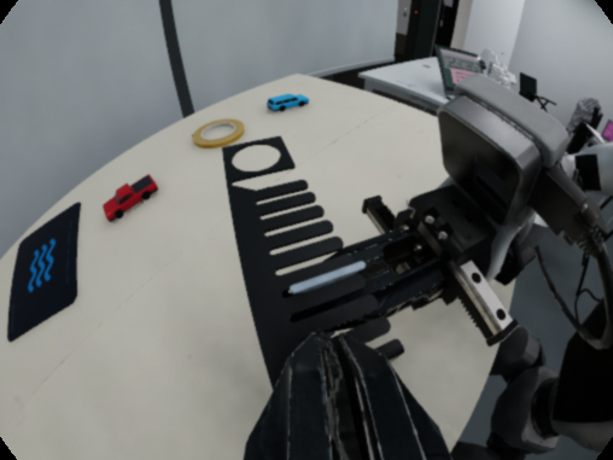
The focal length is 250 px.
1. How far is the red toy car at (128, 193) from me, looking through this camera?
34.7 cm
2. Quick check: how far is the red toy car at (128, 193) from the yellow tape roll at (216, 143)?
20.1 cm
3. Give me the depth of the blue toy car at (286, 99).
56.2 cm
